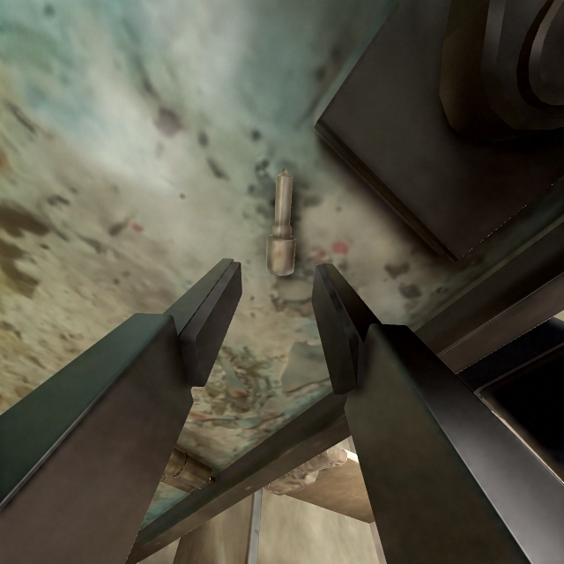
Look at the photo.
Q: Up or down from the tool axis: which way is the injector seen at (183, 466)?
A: Down
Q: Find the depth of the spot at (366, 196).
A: Around 8.9 centimeters
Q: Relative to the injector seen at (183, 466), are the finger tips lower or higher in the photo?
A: Higher
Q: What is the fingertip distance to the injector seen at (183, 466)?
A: Around 21.9 centimeters
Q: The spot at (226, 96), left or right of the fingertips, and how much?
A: Left by 2.0 centimeters
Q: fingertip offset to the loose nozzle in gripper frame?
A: Right by 0.2 centimeters, up by 0.7 centimeters and forward by 1.4 centimeters
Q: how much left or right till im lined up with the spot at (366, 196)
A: Right by 4.1 centimeters
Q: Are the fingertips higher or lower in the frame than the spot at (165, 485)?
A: Higher
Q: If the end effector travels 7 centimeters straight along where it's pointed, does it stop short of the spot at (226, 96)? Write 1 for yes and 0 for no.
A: 0
